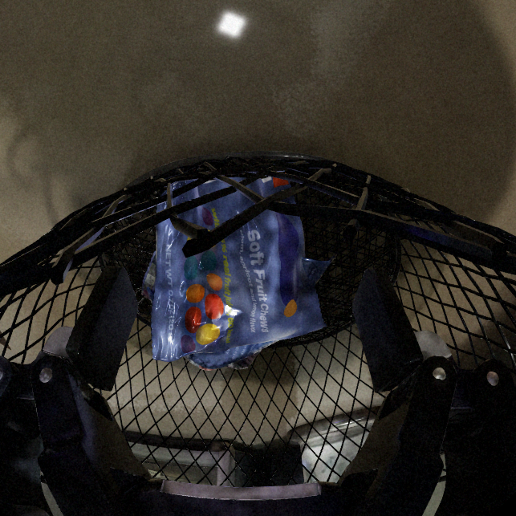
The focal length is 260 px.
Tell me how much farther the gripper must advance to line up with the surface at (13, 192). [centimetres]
1.8 cm.
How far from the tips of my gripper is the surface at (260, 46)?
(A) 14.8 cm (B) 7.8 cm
(B) 7.8 cm
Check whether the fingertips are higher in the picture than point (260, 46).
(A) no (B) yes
(A) no
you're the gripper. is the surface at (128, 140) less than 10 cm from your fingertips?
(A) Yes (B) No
(A) Yes
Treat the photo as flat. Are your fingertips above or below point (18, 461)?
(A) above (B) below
(A) above
